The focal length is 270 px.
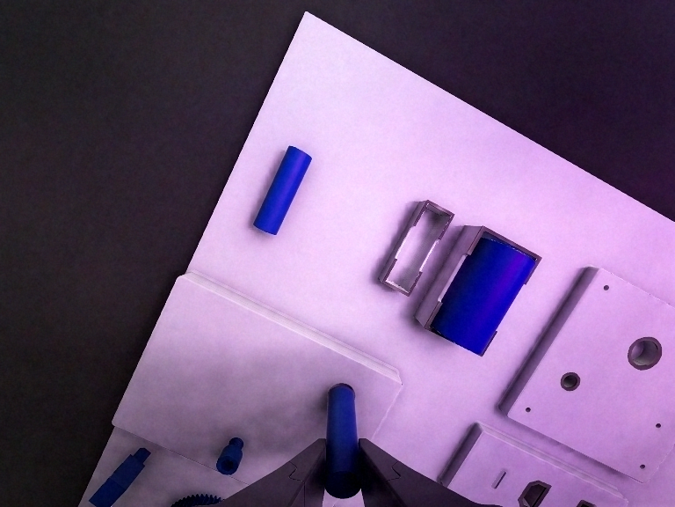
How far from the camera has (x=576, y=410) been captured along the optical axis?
0.174 m

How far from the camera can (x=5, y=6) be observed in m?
0.156

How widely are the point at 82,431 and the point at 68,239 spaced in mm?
134

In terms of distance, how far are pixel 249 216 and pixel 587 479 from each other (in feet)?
0.936

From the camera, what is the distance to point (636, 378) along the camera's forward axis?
0.172 metres

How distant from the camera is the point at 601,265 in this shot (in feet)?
0.564

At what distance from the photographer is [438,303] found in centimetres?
15.3

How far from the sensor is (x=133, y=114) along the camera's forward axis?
0.538 feet

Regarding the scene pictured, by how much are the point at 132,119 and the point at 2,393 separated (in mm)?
206

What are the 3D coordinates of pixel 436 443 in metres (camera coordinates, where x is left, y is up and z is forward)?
(-0.068, -0.130, 0.185)

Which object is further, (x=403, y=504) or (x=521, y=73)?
(x=521, y=73)

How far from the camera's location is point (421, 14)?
15.9 cm

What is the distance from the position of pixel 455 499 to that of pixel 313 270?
4.79 inches

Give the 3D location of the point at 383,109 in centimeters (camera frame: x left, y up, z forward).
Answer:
(-2.7, 8.5, 15.9)

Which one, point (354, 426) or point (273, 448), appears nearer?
point (354, 426)

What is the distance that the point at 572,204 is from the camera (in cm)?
16.7

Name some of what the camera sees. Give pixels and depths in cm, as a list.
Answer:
- small blue fastener [229, 466]: 15.8 cm
- large blue cylinder [480, 317]: 14.0 cm
- small blue cylinder [274, 202]: 15.0 cm
- blue peg [350, 482]: 11.4 cm
